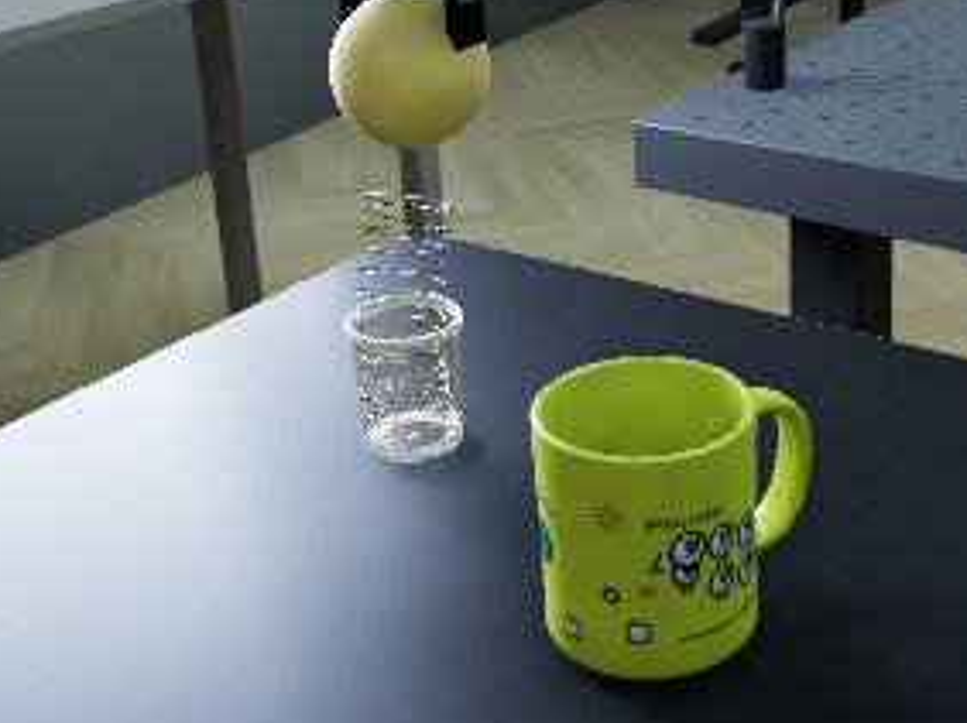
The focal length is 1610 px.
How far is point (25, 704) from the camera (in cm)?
61.4
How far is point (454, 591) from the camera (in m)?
0.674
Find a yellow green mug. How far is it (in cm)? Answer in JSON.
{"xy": [629, 464], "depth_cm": 58.0}
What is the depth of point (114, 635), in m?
0.654
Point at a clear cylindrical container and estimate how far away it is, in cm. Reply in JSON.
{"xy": [406, 423], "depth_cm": 76.9}
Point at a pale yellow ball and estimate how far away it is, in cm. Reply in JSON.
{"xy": [375, 66], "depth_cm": 72.1}
